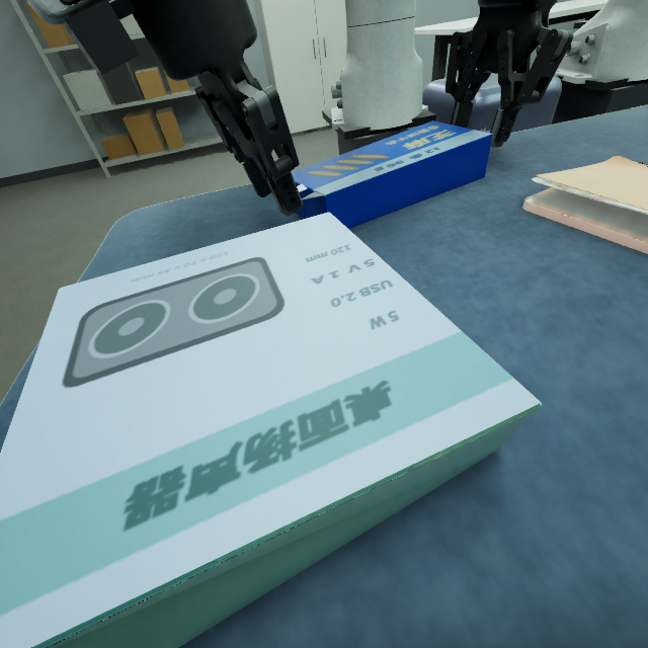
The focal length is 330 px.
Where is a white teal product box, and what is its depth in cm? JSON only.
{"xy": [176, 464], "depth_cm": 10.3}
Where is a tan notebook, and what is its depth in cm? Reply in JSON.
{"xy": [604, 189], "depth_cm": 28.7}
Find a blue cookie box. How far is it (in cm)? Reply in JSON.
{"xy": [421, 171], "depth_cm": 34.7}
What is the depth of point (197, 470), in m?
0.10
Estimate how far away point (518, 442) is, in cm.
16.5
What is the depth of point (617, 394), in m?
0.18
